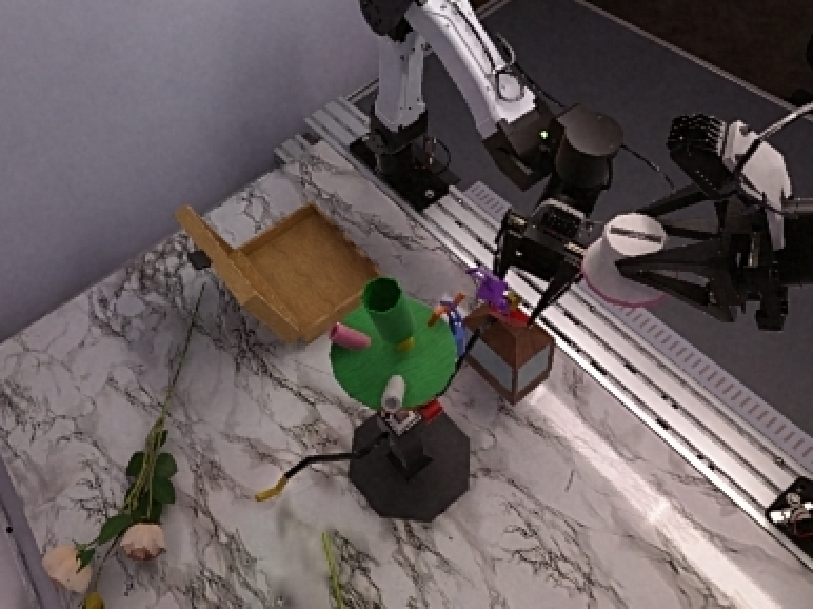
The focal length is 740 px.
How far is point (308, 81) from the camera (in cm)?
134.5
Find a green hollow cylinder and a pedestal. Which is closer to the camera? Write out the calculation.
Green hollow cylinder: pixel (378, 300), depth ≈ 67.9 cm
Pedestal: pixel (418, 498), depth ≈ 90.6 cm
Depths: 67.9 < 90.6
Answer: green hollow cylinder
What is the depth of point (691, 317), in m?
1.002
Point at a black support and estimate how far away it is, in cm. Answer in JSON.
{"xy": [392, 433], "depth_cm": 83.4}
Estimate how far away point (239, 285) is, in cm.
95.0
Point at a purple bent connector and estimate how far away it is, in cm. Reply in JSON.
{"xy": [496, 285], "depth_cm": 71.0}
